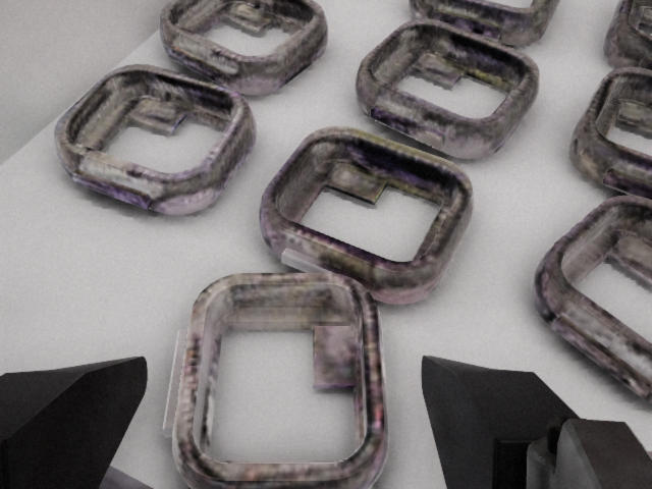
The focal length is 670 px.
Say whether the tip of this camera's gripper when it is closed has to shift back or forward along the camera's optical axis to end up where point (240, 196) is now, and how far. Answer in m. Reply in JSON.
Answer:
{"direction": "forward", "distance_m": 0.046}

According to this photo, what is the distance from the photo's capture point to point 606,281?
0.165 metres

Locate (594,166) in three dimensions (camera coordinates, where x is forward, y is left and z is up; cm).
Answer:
(18.2, -7.3, 2.1)

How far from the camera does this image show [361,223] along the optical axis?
0.580 feet

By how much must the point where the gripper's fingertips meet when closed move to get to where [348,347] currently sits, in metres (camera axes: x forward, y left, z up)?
(0.013, -0.014, 0.002)

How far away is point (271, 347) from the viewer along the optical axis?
6.03 inches

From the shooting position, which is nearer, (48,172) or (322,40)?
(48,172)

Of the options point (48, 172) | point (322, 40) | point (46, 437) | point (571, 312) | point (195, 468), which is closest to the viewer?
point (46, 437)

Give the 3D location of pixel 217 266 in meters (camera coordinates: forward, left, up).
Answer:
(0.168, 0.027, -0.006)

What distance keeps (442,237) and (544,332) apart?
0.032 meters

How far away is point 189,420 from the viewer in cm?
12.9

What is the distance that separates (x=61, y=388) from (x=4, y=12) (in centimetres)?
15.4

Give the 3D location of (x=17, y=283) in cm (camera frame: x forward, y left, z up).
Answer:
(16.4, 7.6, -1.0)

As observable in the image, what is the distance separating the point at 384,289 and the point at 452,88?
0.288 feet

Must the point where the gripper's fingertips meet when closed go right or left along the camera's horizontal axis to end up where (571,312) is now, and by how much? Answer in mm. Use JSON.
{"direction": "right", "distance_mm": 63}

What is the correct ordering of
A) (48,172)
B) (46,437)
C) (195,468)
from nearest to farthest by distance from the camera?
(46,437) < (195,468) < (48,172)

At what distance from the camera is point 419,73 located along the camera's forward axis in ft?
0.713

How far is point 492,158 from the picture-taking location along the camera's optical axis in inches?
7.58

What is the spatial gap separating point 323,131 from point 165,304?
62 millimetres

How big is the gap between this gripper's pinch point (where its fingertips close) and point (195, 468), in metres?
0.026

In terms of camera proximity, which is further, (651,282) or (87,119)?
(87,119)

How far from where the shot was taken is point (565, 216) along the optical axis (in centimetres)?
17.9

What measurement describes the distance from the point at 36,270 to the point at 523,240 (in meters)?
0.124

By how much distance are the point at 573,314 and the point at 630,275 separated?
0.097 feet

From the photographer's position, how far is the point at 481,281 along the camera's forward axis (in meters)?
0.165

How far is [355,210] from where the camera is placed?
18.0 centimetres
